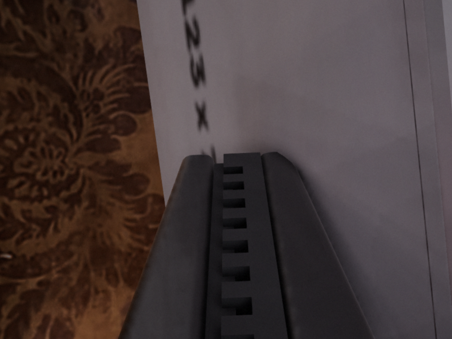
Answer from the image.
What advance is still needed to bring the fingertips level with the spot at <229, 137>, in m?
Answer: Roughly 0.012 meters.
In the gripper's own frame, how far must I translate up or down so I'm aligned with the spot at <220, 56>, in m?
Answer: Up: 0.020 meters.
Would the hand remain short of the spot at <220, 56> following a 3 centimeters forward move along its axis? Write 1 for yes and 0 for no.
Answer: 0
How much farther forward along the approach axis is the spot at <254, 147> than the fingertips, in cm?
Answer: Roughly 0.5 centimeters.
